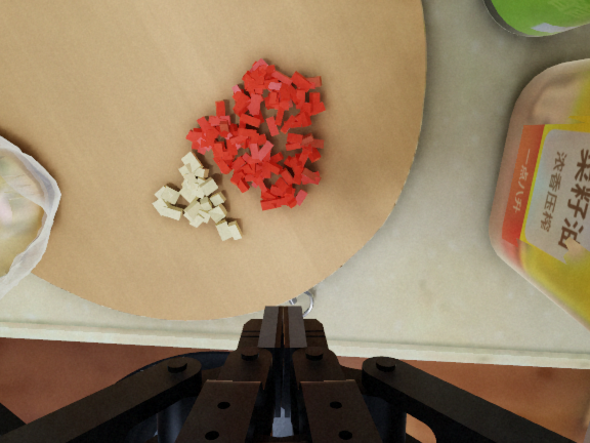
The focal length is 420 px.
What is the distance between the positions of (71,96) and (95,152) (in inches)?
1.43

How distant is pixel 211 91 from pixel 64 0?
3.91 inches

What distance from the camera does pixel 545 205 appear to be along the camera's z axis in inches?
9.00

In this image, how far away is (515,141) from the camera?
0.874 ft

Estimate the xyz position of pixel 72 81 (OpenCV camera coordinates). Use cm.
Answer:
(-13.9, -8.7, 26.1)

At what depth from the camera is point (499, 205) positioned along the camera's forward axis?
281 millimetres

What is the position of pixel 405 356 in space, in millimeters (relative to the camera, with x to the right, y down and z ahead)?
(86, 106, 331)

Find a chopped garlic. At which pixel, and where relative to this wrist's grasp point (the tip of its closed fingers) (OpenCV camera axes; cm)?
[191,166], offset (-6.2, -7.7, 11.2)

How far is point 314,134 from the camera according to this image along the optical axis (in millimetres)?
269

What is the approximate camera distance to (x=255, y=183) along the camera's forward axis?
0.269 m

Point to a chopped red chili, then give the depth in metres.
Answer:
(253, 78), 0.252 metres

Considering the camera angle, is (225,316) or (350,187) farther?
(225,316)

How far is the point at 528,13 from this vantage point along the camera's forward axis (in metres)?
0.230

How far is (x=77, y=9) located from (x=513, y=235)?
0.972 feet

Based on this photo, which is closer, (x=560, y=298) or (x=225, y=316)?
(x=560, y=298)

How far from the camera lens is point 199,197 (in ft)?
0.885

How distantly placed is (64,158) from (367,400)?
9.99 inches

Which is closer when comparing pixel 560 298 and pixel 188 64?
pixel 560 298

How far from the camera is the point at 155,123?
267mm
